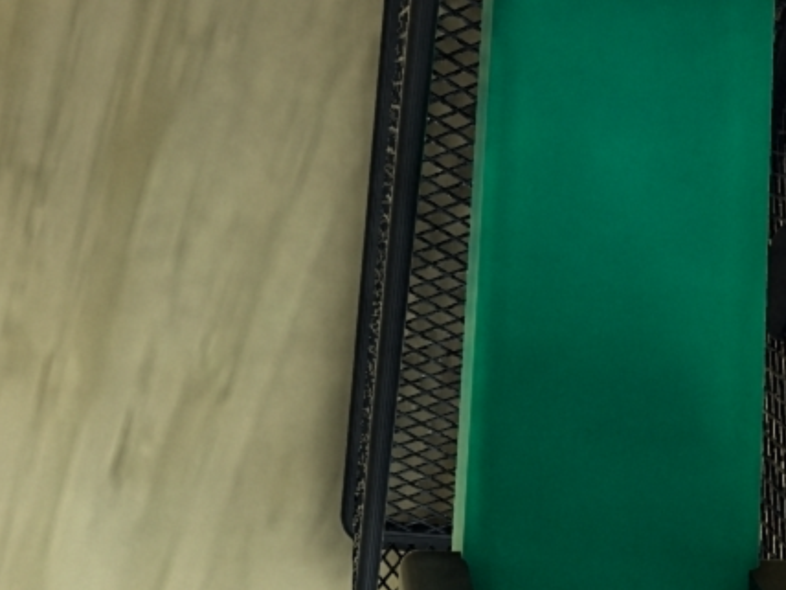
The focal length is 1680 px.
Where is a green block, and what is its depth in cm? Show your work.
Location: (643, 353)
Edges: (462, 363), (763, 378)
Span in pixels = √((763 − 462)² + (378 − 363)²) = 301 px
Real span ≈ 3.0 cm
Depth = focal length × real span ÷ span in pixels = 1680 × 3.0 ÷ 301 = 16.7 cm
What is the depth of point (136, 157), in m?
0.249
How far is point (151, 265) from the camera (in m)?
0.261
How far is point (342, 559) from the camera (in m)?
0.302
